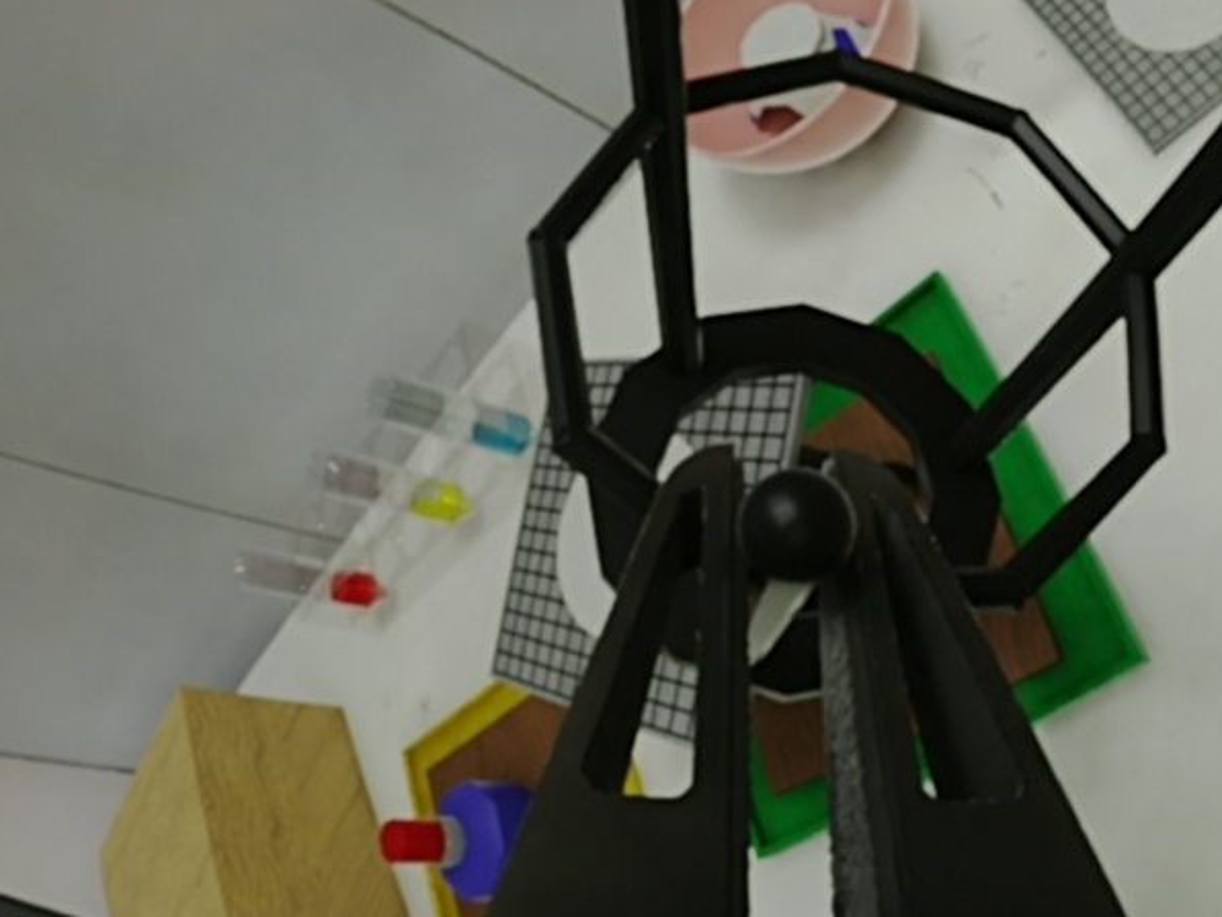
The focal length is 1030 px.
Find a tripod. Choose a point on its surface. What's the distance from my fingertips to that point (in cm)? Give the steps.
Where the fingertips would meet: pixel (780, 488), depth ≈ 12.4 cm
Tripod: pixel (812, 349), depth ≈ 24.1 cm
Forward = object depth - fingertip depth = 24.1 - 12.4 = 11.7 cm
Right of the fingertips ≈ 1.4 cm
Down from the fingertips ≈ -2.3 cm
Straight-line distance = √(forward² + right² + down²) = √(11.7² + 1.4² + (-2.3)²) = 12.0 cm
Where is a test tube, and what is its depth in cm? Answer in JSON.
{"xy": [343, 476], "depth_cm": 57.0}
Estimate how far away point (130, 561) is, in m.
0.70
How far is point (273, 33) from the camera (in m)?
0.48
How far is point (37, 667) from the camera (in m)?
0.73
